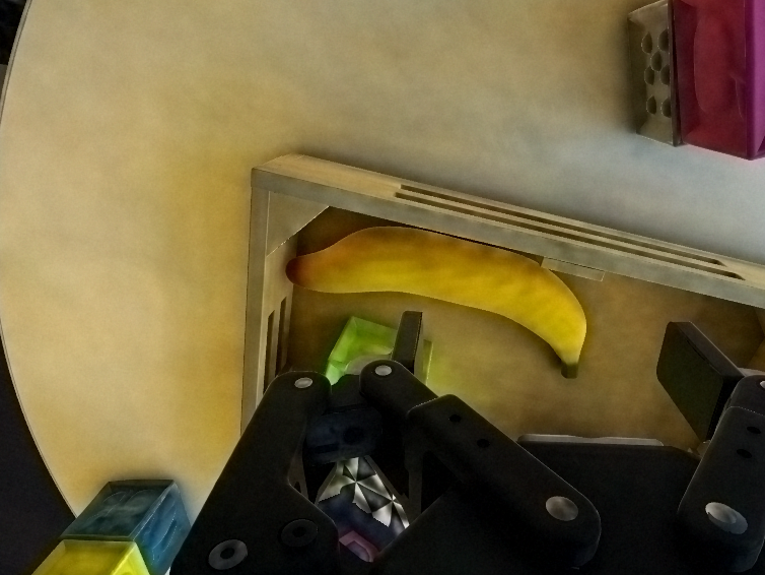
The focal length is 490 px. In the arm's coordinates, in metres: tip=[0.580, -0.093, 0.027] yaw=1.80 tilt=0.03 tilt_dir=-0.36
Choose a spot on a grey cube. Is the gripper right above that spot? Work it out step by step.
Grey cube: pixel (653, 46)
Spot straight below the gripper: (517, 242)
Error right in the image ~ 0.048 m
Error up in the image ~ 0.093 m
Image right, in the arm's axes = (cos(yaw), sin(yaw)) = (cos(1.80), sin(1.80)) = (-0.227, 0.974)
Image up, in the arm's axes = (-sin(yaw), cos(yaw)) = (-0.974, -0.227)
Move = error right * image right + error up * image up = 0.048 * (-0.227, 0.974) + 0.093 * (-0.974, -0.227) = (-0.101, 0.026) m
New position = tip + move = (0.580, -0.093) + (-0.101, 0.026) = (0.479, -0.067) m
Distance to move = sqrt((-0.101)**2 + 0.026**2) = 0.104 m
Lined up (within 0.02 m)? 0.104 >= 0.02, so no
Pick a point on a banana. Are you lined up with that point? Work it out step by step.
Banana: pixel (423, 264)
Spot straight below the gripper: (517, 242)
Error right in the image ~ -0.050 m
Error up in the image ~ -0.004 m
Image right, in the arm's axes = (cos(yaw), sin(yaw)) = (cos(1.80), sin(1.80)) = (-0.227, 0.974)
Image up, in the arm's axes = (-sin(yaw), cos(yaw)) = (-0.974, -0.227)
Move = error right * image right + error up * image up = -0.050 * (-0.227, 0.974) + (-0.004) * (-0.974, -0.227) = (0.015, -0.048) m
New position = tip + move = (0.580, -0.093) + (0.015, -0.048) = (0.595, -0.141) m
Distance to move = sqrt(0.015**2 + (-0.048)**2) = 0.050 m
Lined up (within 0.02 m)? 0.050 >= 0.02, so no
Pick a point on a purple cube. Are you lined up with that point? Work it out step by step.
Purple cube: pixel (749, 63)
Spot straight below the gripper: (517, 242)
Error right in the image ~ 0.050 m
Error up in the image ~ 0.085 m
Image right, in the arm's axes = (cos(yaw), sin(yaw)) = (cos(1.80), sin(1.80)) = (-0.227, 0.974)
Image up, in the arm's axes = (-sin(yaw), cos(yaw)) = (-0.974, -0.227)
Move = error right * image right + error up * image up = 0.050 * (-0.227, 0.974) + 0.085 * (-0.974, -0.227) = (-0.094, 0.029) m
New position = tip + move = (0.580, -0.093) + (-0.094, 0.029) = (0.486, -0.064) m
Distance to move = sqrt((-0.094)**2 + 0.029**2) = 0.098 m
Lined up (within 0.02 m)? 0.098 >= 0.02, so no
